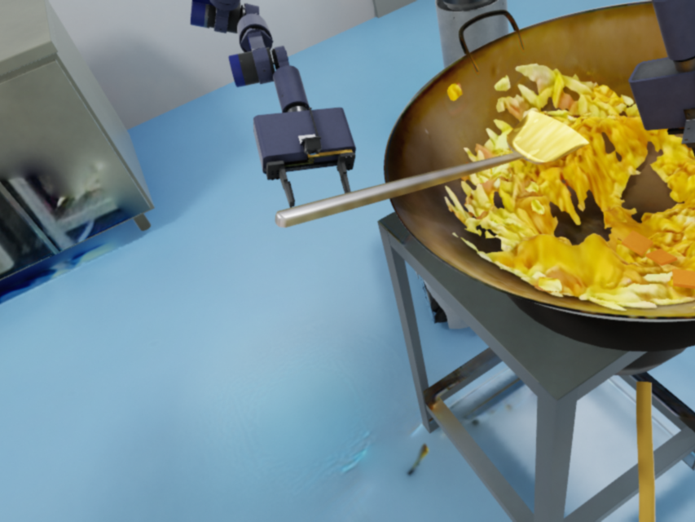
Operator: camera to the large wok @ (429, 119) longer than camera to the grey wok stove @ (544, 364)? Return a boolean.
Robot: true
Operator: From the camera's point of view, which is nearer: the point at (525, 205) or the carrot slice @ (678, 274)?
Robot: carrot slice @ (678, 274)
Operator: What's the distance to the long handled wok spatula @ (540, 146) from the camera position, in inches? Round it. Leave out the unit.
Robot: 35
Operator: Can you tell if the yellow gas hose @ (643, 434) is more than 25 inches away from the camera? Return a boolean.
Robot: true
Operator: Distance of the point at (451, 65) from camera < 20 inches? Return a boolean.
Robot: false
